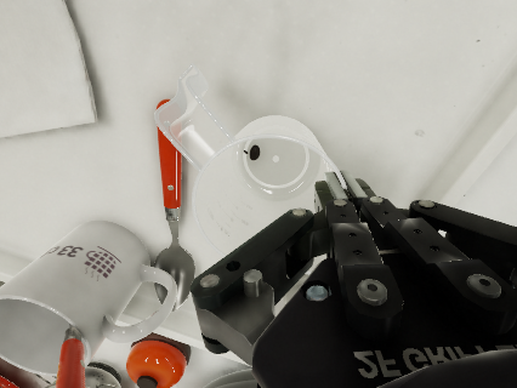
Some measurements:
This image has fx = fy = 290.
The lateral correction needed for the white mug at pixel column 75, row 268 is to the left.
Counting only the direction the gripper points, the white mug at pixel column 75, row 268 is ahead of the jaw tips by 0.5 inches.
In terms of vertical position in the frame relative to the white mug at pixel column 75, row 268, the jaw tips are further up.
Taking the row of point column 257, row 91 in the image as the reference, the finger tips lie below it.
